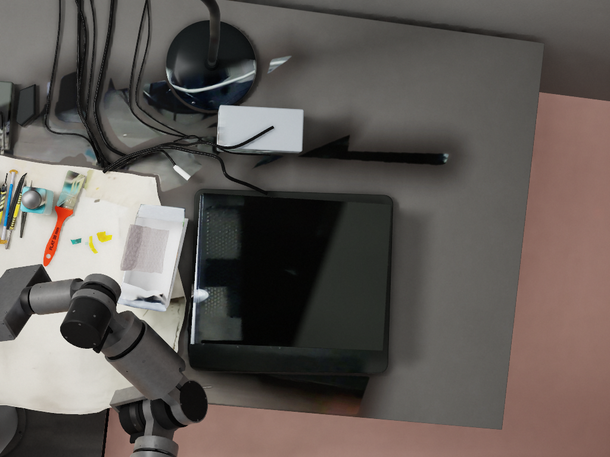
Edge to edge, how wide is the black machine? (Unit: m) Answer in JSON. Answer: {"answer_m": 0.40}
What's the length of the vector from the black cable near column 262, row 132 to the white box near column 243, row 128? (Unit: m) Answer in JSON. Answer: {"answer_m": 0.04}
